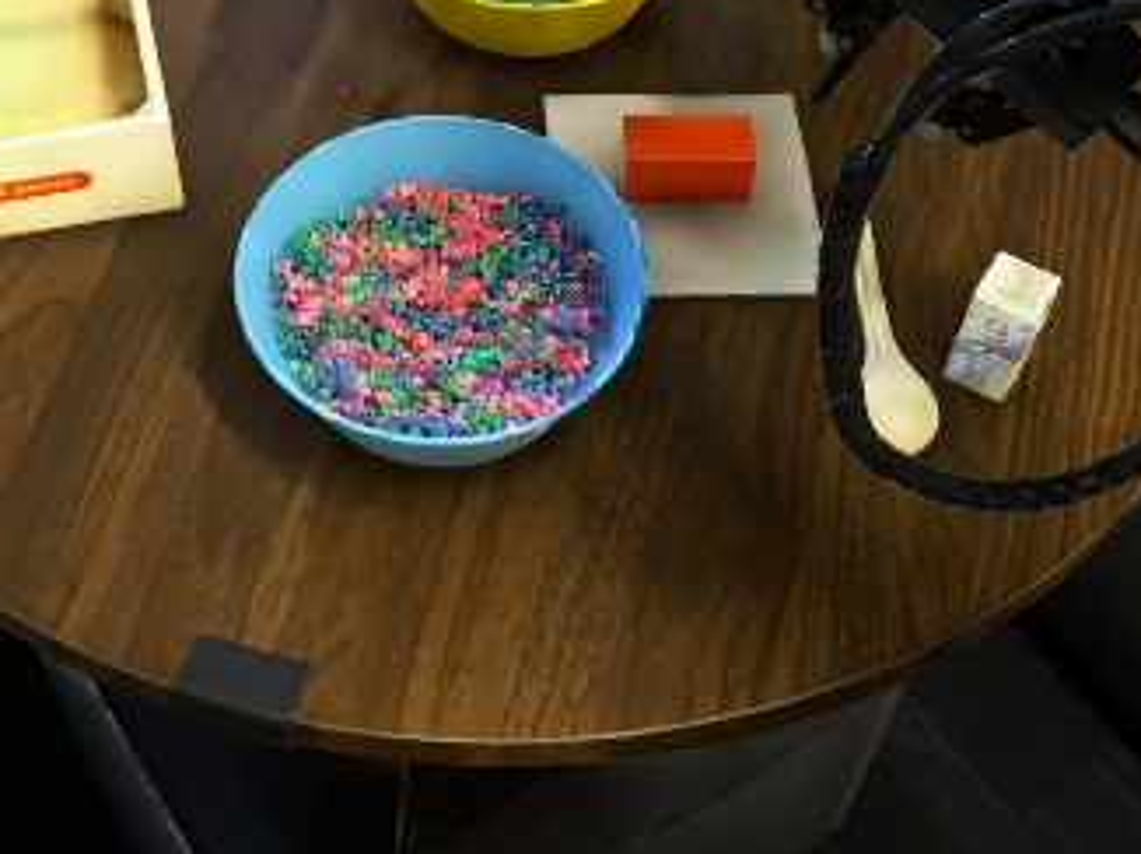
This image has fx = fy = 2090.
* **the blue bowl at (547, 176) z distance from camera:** 93.0 centimetres.
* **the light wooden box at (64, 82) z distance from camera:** 101.6 centimetres.
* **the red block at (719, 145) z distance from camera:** 96.7 centimetres.
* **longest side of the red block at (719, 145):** 6.2 centimetres.
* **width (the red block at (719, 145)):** 4.1 centimetres.
